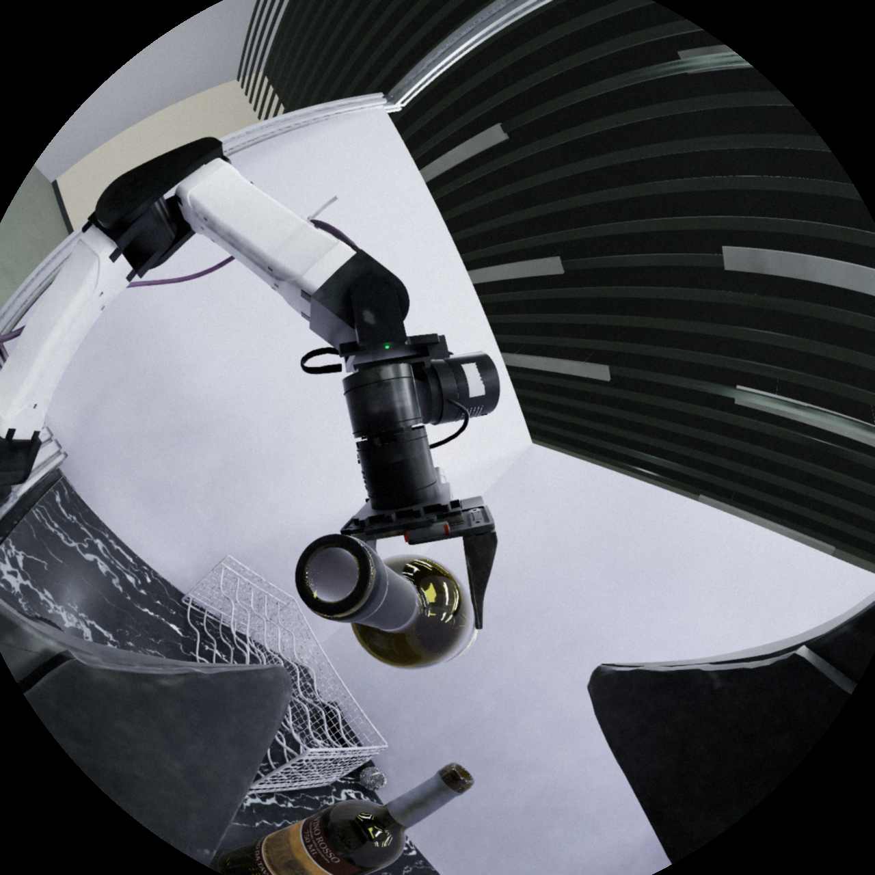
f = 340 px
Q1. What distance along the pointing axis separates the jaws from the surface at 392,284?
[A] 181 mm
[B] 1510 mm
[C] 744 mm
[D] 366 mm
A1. A

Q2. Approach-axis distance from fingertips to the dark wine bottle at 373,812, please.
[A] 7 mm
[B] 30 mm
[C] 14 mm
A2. B

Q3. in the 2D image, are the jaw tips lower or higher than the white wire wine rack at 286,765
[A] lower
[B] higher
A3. B

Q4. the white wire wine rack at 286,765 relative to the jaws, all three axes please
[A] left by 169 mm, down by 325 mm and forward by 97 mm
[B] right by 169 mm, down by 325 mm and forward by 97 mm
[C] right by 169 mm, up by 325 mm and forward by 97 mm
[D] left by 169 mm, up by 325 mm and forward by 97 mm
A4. A

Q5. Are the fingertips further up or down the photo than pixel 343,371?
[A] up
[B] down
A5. B

